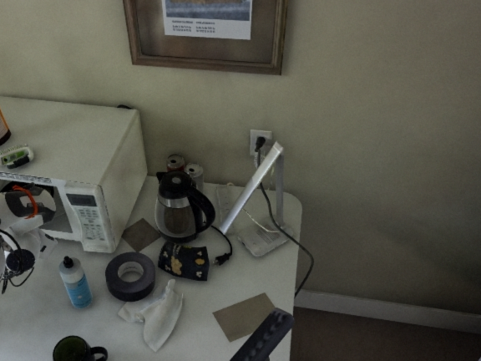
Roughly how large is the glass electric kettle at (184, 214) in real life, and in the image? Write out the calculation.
True size ≈ 23.6 cm
Edges: (184, 172), (184, 242)
Size in the image = 242 - 172 = 70 px
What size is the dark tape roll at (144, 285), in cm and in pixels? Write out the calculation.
True size ≈ 15.6 cm
Edges: (128, 252), (132, 301)
Size in the image = sqrt((132 - 128)^2 + (301 - 252)^2) = 49 px
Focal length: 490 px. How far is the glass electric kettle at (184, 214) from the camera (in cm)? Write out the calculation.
Distance = focal length * true size / size in the image = 490 * 23.6 / 70 = 165.2 cm
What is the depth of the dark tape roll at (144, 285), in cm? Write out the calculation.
Distance = focal length * true size / size in the image = 490 * 15.6 / 49 = 156.0 cm
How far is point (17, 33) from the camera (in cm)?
154.2
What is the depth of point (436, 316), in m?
2.10
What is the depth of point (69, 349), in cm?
132.4
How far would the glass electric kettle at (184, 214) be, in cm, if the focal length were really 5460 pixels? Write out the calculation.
Distance = focal length * true size / size in the image = 5460 * 23.6 / 70 = 1840.8 cm
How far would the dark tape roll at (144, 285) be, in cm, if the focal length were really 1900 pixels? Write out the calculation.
Distance = focal length * true size / size in the image = 1900 * 15.6 / 49 = 604.9 cm
